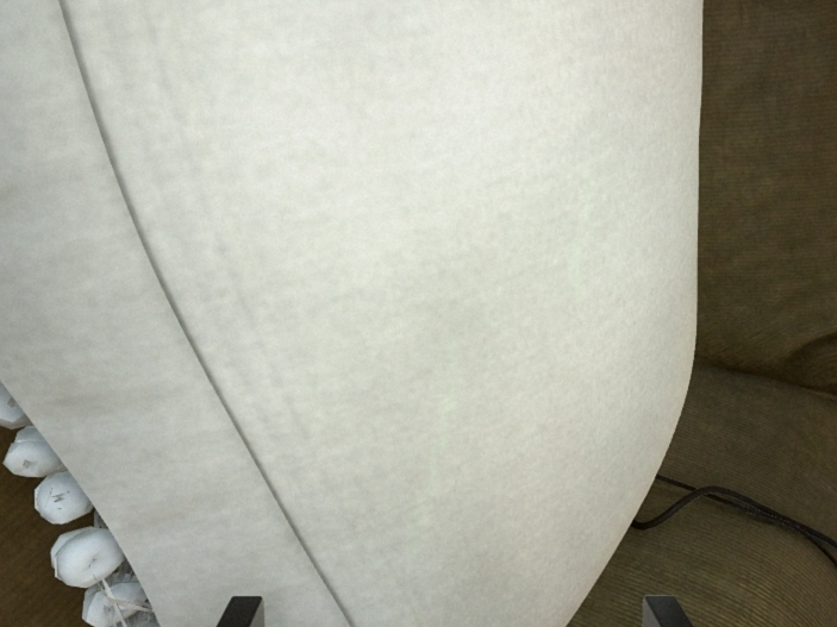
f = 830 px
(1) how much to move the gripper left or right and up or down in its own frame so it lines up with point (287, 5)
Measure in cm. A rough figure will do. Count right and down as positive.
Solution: (-4, -15)
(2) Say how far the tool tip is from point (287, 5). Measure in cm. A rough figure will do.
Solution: 15
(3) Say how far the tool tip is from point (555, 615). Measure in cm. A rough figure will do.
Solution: 18
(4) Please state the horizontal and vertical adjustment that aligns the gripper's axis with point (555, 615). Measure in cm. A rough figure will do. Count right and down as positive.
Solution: (5, 8)
